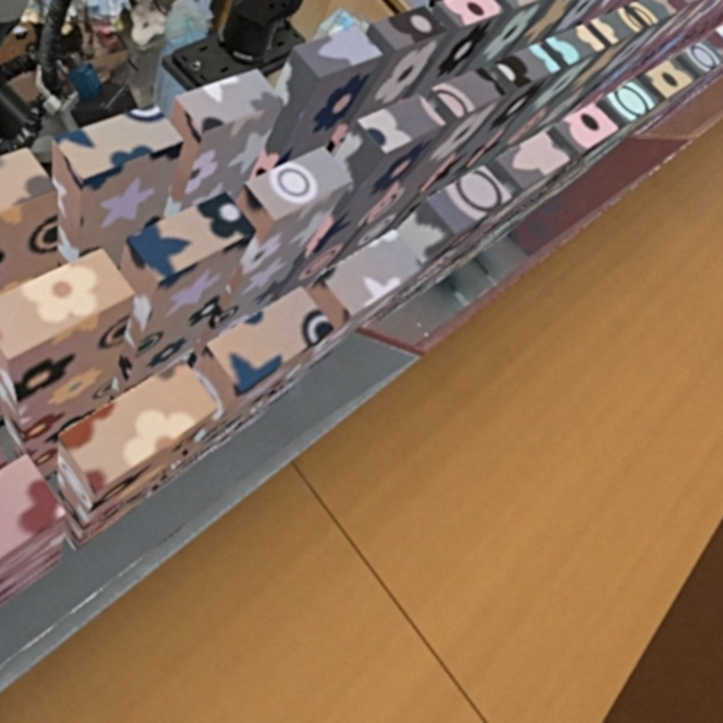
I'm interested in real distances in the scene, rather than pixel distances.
Q1. I'm wondering how far the point at (x=190, y=279) is from the point at (x=287, y=352). No need to be exact.
A1. Around 1 inch, point to point.

Q2. Report the point-to-point distance between the point at (x=124, y=432) and the point at (x=276, y=61). No need to be exact.
A2. Straight line: 30 inches.

Q3. What's the distance between the point at (x=439, y=8) and the point at (x=343, y=248)? No need to be exact.
A3. About 4 inches apart.

Q4. Answer this for the image: the point at (x=439, y=8) closer to the camera than the point at (x=190, y=279)? (Y/N)
A4. N

Q5. Where along the depth axis is the point at (x=344, y=213), counting from the camera? No need to be exact.
A5. Depth: 7 inches.

Q6. Which one is closer up, the point at (x=276, y=61) or the point at (x=343, y=248)?
A6. The point at (x=343, y=248) is closer to the camera.

